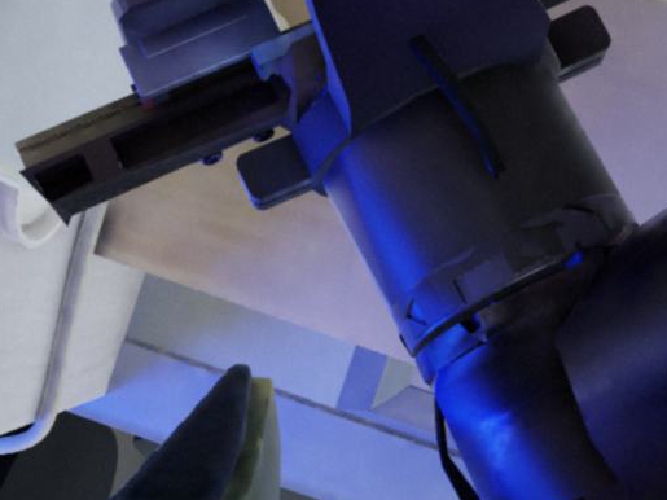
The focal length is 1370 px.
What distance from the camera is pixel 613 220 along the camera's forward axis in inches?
10.83

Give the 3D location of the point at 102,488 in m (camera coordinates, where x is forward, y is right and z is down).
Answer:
(1.929, -0.315, 0.328)

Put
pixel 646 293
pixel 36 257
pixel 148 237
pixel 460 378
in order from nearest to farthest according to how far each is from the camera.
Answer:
1. pixel 646 293
2. pixel 460 378
3. pixel 36 257
4. pixel 148 237

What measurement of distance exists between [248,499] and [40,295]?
0.544 meters

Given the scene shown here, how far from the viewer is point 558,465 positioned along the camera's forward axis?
259mm

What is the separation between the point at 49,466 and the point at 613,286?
148.4 centimetres

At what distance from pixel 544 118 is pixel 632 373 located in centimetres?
6.0

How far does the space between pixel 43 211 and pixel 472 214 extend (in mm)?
360

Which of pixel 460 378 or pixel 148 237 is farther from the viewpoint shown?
pixel 148 237

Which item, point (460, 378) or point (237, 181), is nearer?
point (460, 378)

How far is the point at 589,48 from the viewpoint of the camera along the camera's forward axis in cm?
30.2

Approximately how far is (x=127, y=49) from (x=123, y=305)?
0.472 metres

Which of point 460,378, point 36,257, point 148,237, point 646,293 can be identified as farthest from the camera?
point 148,237

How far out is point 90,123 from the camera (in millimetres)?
301

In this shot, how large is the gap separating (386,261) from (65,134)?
75 mm

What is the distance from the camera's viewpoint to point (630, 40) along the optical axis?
60.5 centimetres

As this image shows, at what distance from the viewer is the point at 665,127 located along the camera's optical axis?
60.5 centimetres

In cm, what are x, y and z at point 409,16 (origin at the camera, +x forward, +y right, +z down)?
(24.7, 1.4, -4.2)

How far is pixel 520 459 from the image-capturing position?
0.264 metres

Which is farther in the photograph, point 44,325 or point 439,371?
point 44,325

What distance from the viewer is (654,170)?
0.607m

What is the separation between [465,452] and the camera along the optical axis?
276mm

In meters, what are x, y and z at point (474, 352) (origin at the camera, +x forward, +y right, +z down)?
(0.268, 0.028, 0.020)
